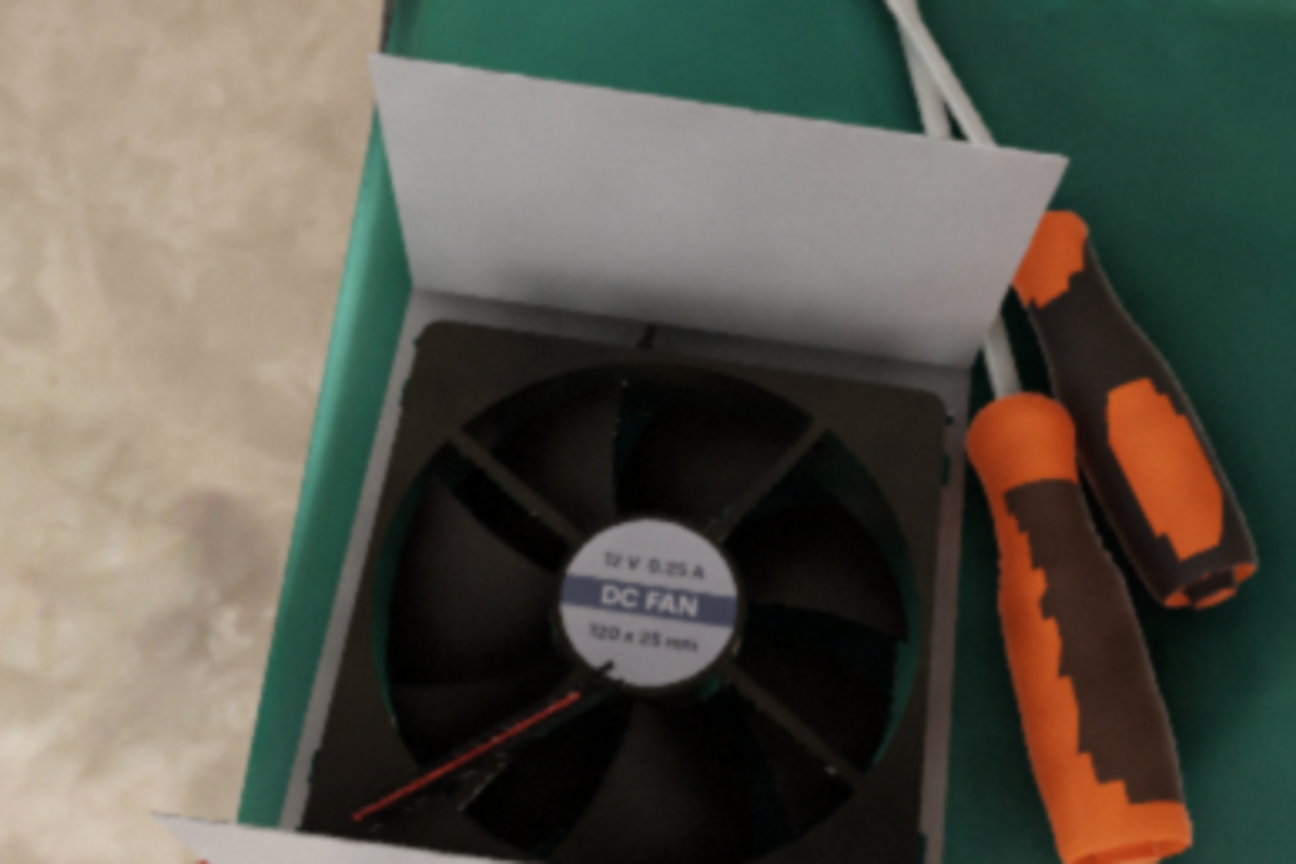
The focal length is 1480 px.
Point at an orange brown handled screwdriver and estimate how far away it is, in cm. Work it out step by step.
Location: (1049, 601)
Opposite edges: (998, 606), (1121, 576)
Size in the image = sqrt((1121 - 998)^2 + (606 - 576)^2) = 127 px
Real size ≈ 2.7 cm
Distance from the camera = focal length * real size / size in the image = 1480 * 2.7 / 127 = 31.5 cm
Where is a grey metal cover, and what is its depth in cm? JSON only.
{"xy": [564, 185], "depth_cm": 32.2}
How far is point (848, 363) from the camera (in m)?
0.368
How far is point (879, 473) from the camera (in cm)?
32.8
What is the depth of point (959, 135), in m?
0.403
